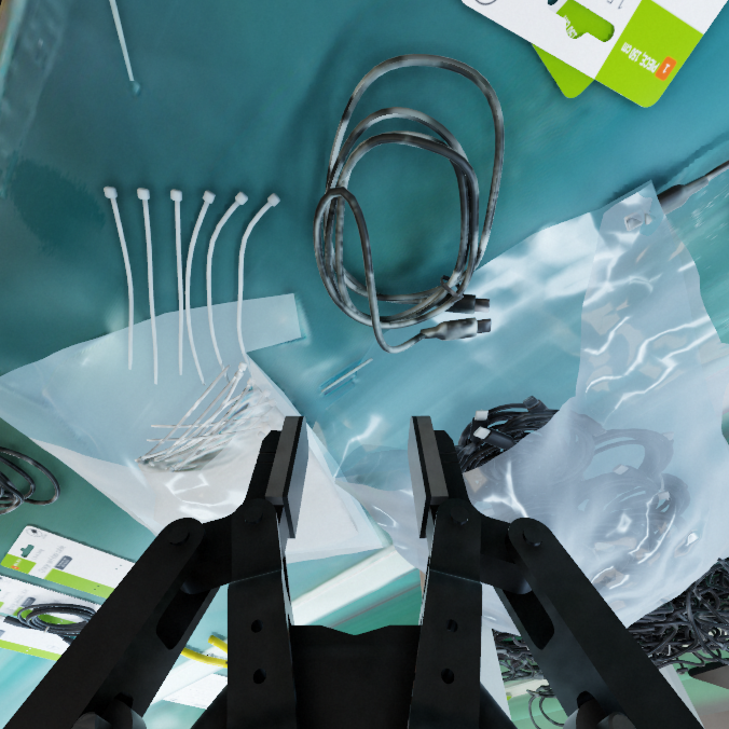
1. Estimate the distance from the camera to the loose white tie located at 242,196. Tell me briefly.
Roughly 20.2 centimeters from the viewpoint.
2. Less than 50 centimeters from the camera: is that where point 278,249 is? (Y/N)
Y
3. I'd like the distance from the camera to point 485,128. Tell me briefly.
Its depth is about 19.1 centimeters.
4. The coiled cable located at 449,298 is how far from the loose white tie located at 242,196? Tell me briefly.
Somewhere around 11.8 centimeters.
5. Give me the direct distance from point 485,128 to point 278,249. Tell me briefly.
Around 11.9 centimeters, point to point.
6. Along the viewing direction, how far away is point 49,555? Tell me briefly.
About 40.2 centimeters.
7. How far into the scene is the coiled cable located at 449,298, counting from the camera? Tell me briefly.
About 21.6 centimeters.
